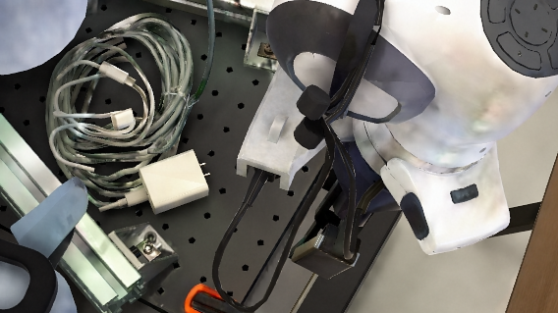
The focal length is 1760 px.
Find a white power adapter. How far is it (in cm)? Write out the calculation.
Position in the image: (189, 185)
Opposite edges: (99, 208), (202, 171)
Span in the image = sqrt((202 - 99)^2 + (208 - 171)^2) = 109 px
Physical span: about 9.0 cm
Depth = focal length * physical span / span in the image = 1760 * 9.0 / 109 = 145.3 cm
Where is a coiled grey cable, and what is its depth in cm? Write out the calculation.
Position in the image: (77, 134)
Opposite edges: (63, 56), (189, 112)
Span in the image = sqrt((189 - 63)^2 + (112 - 56)^2) = 138 px
Physical span: about 12.3 cm
Depth = focal length * physical span / span in the image = 1760 * 12.3 / 138 = 156.9 cm
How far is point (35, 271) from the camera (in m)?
1.330
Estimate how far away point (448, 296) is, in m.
2.205
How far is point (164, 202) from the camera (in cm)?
144.0
